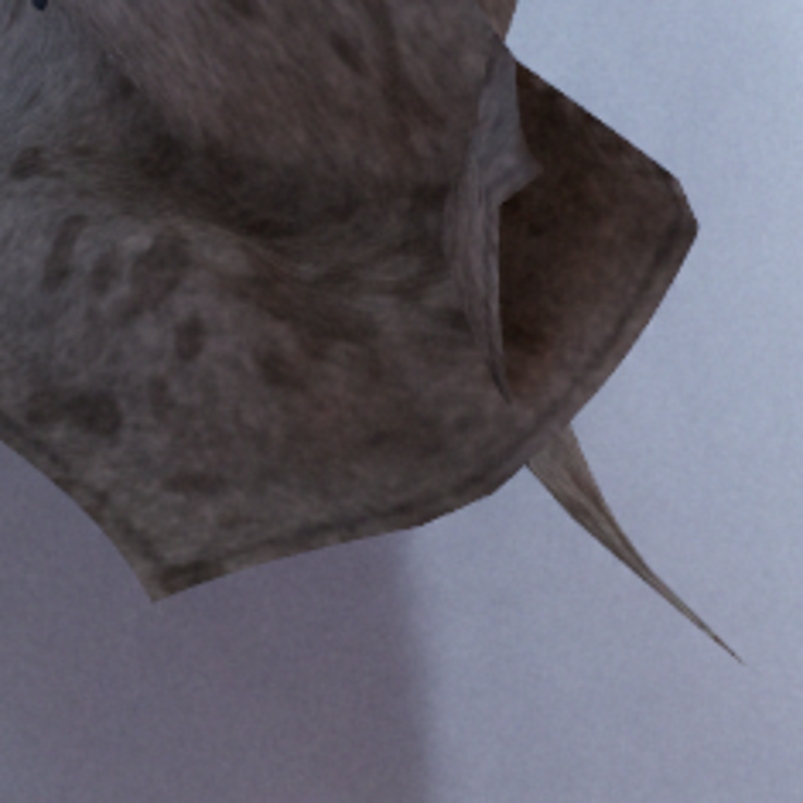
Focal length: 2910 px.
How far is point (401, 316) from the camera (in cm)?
32.0
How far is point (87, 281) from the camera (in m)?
0.342
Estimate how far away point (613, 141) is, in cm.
30.8
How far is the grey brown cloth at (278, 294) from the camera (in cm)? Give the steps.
Real size ~ 7.1 cm
Opposite edges: (71, 502), (515, 58)
Apparent size = sqrt((515 - 71)**2 + (502 - 58)**2) = 628 px
Depth = focal length * real size / apparent size = 2910 * 7.1 / 628 = 32.9 cm
